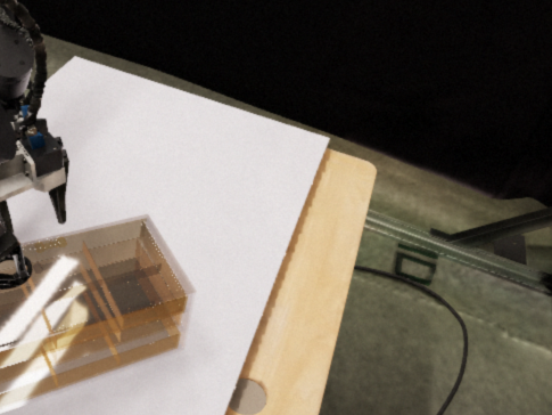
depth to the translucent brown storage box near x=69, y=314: 0.70 m
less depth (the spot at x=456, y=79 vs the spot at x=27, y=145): the spot at x=27, y=145
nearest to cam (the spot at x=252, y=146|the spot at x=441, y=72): the spot at x=252, y=146
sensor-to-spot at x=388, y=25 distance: 1.84 m
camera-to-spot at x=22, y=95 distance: 0.84 m
